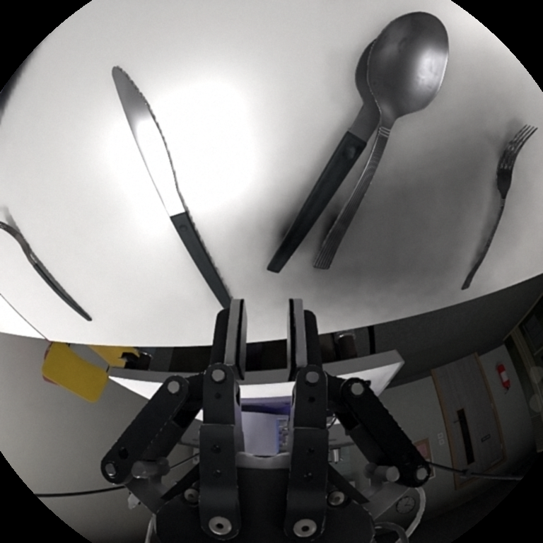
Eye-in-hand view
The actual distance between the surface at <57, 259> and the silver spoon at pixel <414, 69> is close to thirty-three centimetres.
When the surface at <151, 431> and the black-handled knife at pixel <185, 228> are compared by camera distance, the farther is the black-handled knife at pixel <185, 228>.
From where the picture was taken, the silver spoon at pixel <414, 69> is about six centimetres away.
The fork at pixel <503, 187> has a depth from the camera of ten centimetres.
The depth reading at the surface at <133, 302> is twenty-one centimetres.
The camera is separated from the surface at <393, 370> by thirty-one centimetres.
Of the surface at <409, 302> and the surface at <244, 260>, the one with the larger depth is the surface at <409, 302>.
